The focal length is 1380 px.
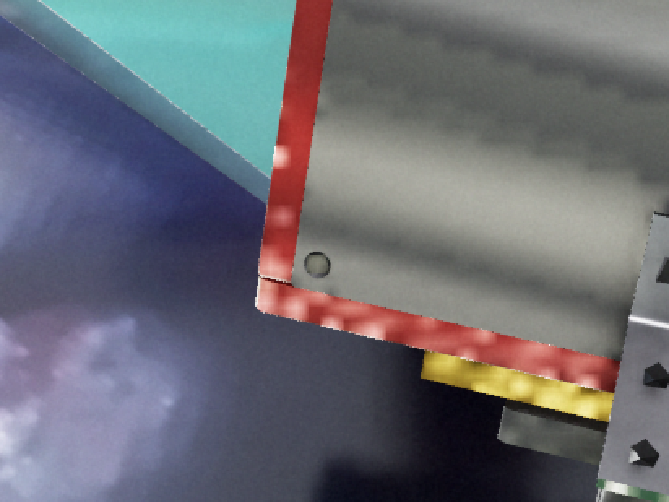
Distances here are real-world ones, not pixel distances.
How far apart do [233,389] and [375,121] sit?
93 mm

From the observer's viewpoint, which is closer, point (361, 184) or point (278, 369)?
point (361, 184)

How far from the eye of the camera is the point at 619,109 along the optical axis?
0.687 ft

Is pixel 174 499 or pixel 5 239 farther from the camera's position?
pixel 5 239

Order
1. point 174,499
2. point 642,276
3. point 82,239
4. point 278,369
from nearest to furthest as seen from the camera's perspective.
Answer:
point 642,276, point 174,499, point 278,369, point 82,239

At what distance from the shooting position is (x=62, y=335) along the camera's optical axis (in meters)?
0.304

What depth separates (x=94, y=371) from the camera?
0.973ft

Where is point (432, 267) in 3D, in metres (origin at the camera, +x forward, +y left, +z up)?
(0.223, -0.016, -0.003)

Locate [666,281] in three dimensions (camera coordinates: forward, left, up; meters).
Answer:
(0.210, -0.051, -0.005)

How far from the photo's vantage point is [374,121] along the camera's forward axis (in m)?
0.219

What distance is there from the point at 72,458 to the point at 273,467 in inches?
1.61

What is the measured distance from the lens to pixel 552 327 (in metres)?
0.221

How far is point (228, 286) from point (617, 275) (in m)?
0.119

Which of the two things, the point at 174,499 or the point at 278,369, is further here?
the point at 278,369

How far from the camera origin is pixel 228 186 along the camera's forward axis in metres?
0.337

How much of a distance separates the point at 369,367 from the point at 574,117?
0.101m

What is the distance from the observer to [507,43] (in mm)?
211

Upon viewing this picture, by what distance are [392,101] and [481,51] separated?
1.6cm

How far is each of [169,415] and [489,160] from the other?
105mm

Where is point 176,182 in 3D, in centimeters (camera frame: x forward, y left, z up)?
(33.8, 3.9, 1.7)

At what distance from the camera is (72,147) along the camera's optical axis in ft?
1.139

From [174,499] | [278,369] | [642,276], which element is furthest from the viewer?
[278,369]

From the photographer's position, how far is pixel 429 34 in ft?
0.701
